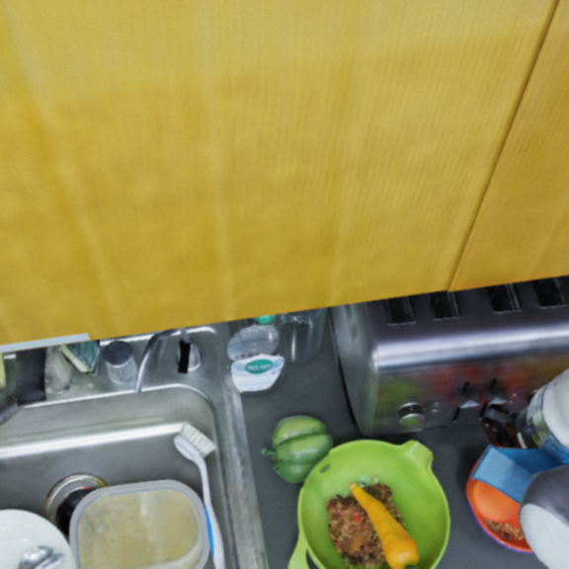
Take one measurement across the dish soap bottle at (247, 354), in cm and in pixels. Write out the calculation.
True span: about 8.7 cm
Opposite edges: (223, 354), (287, 354)
Span in the image = 287 - 223 = 64 px
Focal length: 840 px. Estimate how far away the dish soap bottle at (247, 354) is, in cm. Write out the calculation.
Depth = focal length * true span / span in the image = 840 * 8.7 / 64 = 114.2 cm
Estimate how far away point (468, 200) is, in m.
0.635
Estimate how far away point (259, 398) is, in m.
1.222
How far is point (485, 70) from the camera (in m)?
0.512
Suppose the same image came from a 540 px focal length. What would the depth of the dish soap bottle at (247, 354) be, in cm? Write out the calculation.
Depth = focal length * true span / span in the image = 540 * 8.7 / 64 = 73.4 cm
